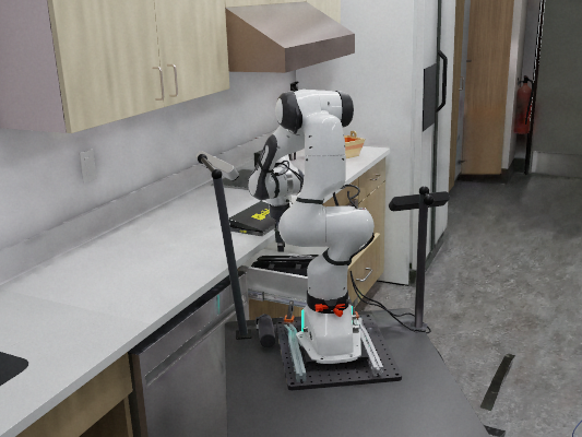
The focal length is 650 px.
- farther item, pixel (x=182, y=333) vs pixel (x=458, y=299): pixel (x=458, y=299)
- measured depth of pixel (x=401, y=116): 363 centimeters
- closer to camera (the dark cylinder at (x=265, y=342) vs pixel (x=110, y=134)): the dark cylinder at (x=265, y=342)
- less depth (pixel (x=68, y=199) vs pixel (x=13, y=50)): pixel (x=13, y=50)
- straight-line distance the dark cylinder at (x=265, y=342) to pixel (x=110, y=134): 109 centimeters
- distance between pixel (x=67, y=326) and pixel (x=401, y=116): 239 centimeters
